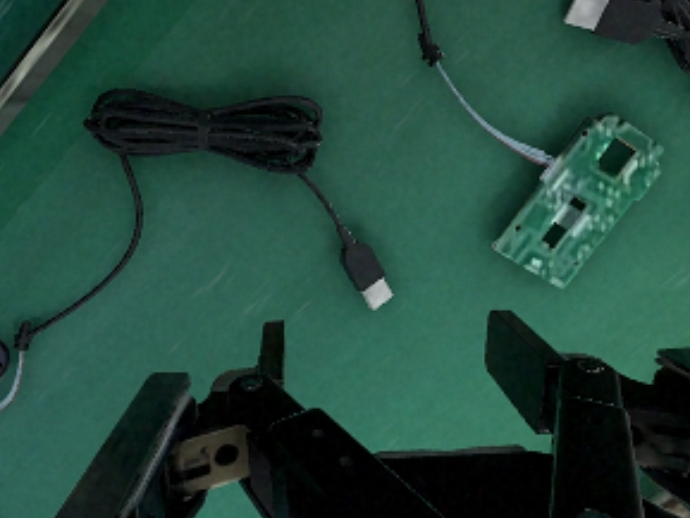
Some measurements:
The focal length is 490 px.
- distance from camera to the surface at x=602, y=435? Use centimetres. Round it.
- 9 centimetres
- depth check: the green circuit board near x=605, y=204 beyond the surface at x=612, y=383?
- Yes
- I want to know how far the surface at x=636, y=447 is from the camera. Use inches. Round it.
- 5 inches
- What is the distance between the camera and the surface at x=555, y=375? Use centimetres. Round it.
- 13 centimetres
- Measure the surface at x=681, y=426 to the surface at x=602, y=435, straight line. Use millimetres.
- 38 millimetres
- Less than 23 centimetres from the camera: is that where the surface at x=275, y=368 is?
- Yes
